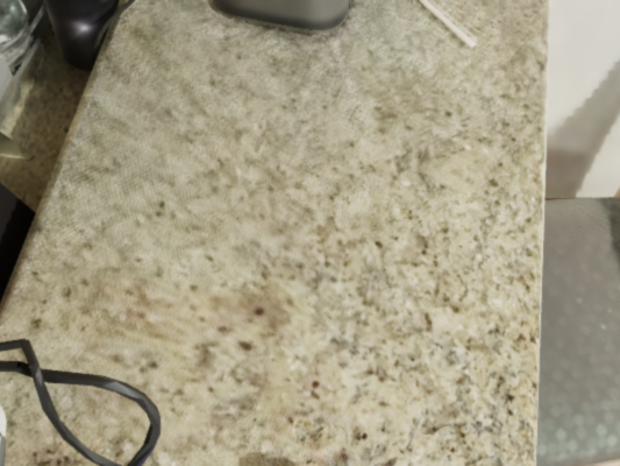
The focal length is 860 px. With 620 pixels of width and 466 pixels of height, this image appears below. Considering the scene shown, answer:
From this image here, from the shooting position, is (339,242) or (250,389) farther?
(339,242)

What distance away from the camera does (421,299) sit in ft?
2.68

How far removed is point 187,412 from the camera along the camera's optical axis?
75.4cm

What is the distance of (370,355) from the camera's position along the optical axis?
78.7 cm

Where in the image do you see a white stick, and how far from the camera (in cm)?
[429,7], 100.9 cm

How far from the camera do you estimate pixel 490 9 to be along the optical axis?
40.07 inches

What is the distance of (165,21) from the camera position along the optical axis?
3.243ft

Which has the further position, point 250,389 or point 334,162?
point 334,162

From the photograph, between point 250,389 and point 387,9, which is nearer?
point 250,389

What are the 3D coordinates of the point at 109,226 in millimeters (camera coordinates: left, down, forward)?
(197, -6, 847)

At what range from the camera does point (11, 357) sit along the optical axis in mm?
775

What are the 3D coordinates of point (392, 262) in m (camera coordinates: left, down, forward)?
(-0.081, 0.029, 0.838)

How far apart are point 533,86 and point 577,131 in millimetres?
523

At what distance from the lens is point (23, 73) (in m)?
1.08

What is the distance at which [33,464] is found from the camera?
727 mm

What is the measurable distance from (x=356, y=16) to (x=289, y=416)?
489 mm

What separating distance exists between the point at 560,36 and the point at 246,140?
602 millimetres

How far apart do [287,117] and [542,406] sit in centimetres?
51.5
